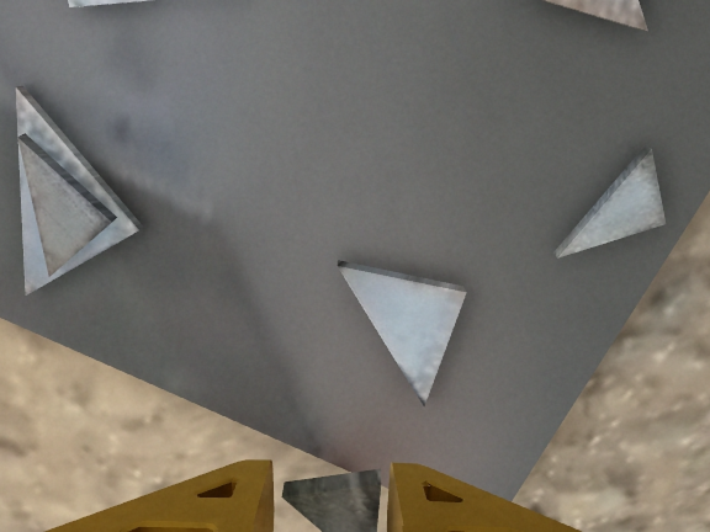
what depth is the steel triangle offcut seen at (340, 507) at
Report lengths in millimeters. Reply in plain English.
About 88 millimeters from the camera.
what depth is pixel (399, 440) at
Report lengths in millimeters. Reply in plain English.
About 150 millimeters from the camera.
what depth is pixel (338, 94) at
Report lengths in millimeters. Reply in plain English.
About 112 millimeters from the camera.
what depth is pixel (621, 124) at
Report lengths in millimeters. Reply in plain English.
About 114 millimeters from the camera.
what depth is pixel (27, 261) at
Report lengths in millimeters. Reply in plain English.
About 123 millimeters from the camera.
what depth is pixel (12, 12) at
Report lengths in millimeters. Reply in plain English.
About 105 millimeters from the camera.
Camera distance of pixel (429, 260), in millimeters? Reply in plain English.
Roughly 128 millimeters from the viewpoint.
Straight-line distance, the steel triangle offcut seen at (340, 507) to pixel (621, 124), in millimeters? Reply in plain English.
roughly 87 millimeters
